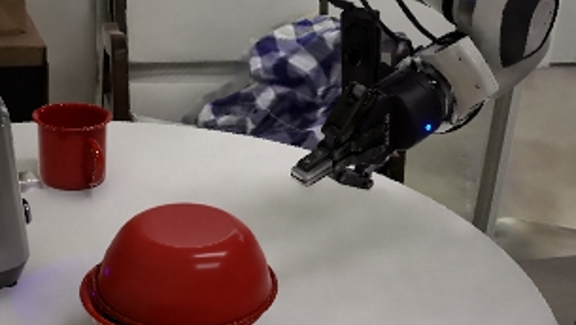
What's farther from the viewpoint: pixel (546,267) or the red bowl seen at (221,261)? pixel (546,267)
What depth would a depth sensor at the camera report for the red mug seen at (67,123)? 118.9 cm
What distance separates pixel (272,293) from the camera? 83.6 cm
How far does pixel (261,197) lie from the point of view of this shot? 117.4 cm
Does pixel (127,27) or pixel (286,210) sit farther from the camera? pixel (127,27)
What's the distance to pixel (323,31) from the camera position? 204.3 cm
